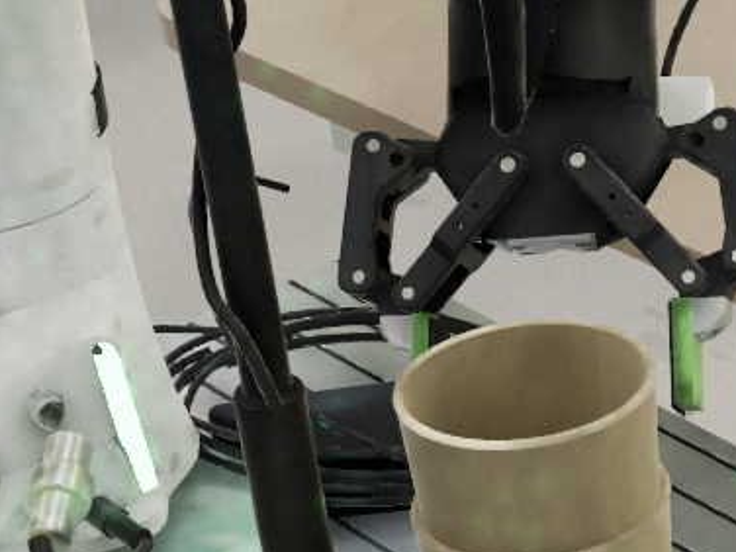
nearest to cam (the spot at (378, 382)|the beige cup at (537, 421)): beige cup at (537, 421)
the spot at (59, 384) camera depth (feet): 5.6
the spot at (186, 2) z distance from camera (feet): 4.0
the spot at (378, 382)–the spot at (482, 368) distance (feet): 1.5
